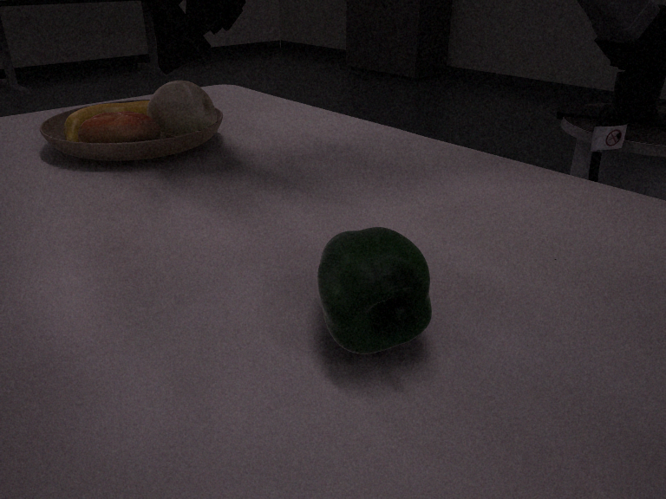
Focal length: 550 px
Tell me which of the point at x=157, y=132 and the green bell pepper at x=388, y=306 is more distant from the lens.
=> the point at x=157, y=132
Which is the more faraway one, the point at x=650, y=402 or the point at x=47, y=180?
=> the point at x=47, y=180
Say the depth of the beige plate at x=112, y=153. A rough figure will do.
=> 62 centimetres
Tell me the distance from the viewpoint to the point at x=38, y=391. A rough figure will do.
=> 31 centimetres
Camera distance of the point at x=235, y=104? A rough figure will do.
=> 92 centimetres
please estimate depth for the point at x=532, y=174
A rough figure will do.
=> 62 centimetres
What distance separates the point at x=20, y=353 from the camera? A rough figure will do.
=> 33 centimetres
